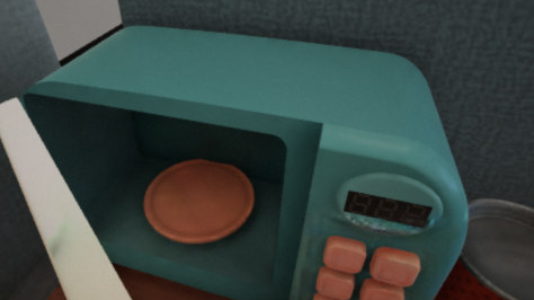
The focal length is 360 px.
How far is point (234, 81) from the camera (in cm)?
16.7
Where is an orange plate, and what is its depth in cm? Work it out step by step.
Position in the image: (216, 202)
Opposite edges: (144, 201), (254, 201)
Size in pixels = 254 - 144 = 110 px
True size ≈ 8.0 cm
Distance from the camera = focal length * true size / size in pixels = 360 * 8.0 / 110 = 26.2 cm
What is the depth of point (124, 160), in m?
0.293
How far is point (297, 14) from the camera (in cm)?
21.6
